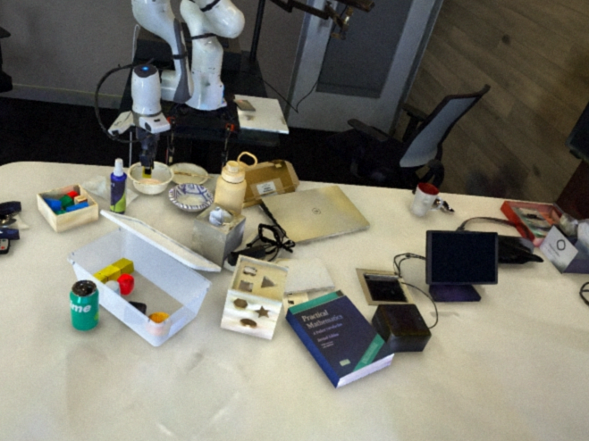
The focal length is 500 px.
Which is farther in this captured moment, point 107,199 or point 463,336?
point 107,199

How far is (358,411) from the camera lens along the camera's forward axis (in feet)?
3.903

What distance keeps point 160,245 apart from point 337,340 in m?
0.521

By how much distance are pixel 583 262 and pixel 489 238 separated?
495 mm

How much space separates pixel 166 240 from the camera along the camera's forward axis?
1.462 m

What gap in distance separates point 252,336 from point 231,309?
102 mm

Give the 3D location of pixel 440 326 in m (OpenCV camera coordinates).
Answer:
(0.427, 0.311, 1.482)

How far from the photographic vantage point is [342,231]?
1730 millimetres

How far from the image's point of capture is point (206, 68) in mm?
1786

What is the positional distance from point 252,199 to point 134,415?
858mm

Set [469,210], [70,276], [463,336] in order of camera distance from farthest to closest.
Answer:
[469,210] > [463,336] > [70,276]

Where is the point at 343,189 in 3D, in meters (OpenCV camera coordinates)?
(0.195, -0.123, 1.987)

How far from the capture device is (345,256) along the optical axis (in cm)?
164.7

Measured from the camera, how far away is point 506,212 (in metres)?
2.090

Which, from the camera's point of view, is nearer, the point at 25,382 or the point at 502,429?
the point at 25,382

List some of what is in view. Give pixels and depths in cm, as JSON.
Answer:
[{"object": "white lid", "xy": [192, 259], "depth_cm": 137.5}, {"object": "black tablet", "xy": [452, 251], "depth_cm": 155.0}, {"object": "blue book", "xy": [350, 351], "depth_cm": 126.9}]

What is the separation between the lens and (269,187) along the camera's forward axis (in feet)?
5.875

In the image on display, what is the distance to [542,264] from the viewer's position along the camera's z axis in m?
1.863
